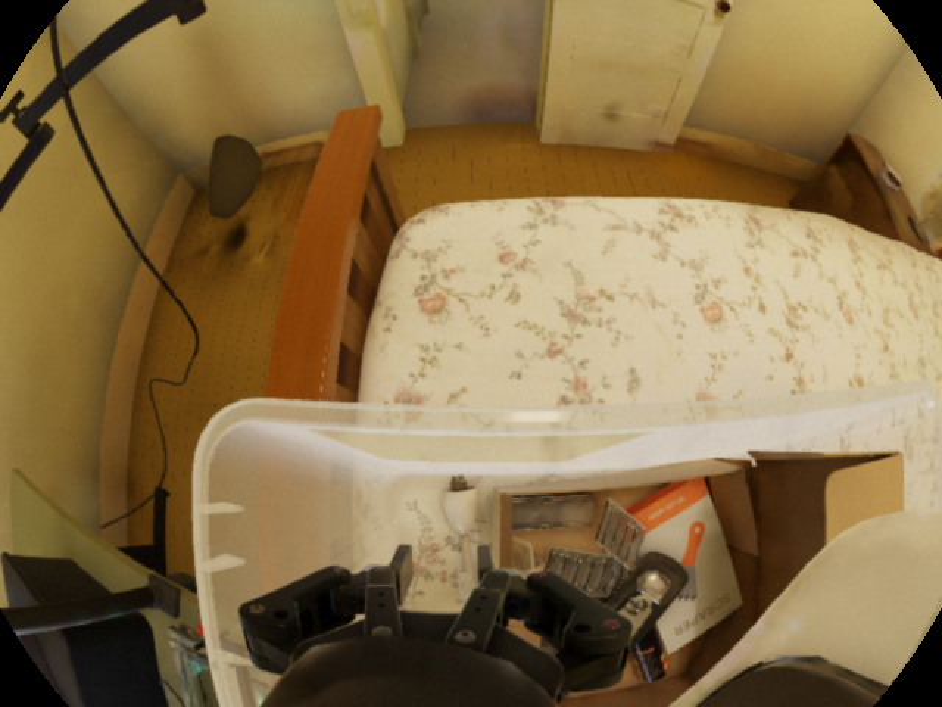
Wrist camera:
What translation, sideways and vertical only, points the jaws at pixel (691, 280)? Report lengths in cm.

31.1 cm to the right and 24.6 cm up

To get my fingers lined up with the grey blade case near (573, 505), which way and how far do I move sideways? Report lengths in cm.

12.0 cm to the right

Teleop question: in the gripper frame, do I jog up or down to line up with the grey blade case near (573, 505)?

down

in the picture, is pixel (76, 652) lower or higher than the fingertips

lower

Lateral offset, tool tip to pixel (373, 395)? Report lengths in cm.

9.9 cm to the left

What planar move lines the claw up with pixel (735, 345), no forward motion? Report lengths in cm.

36.1 cm to the right and 15.5 cm up

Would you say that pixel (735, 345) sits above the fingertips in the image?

yes

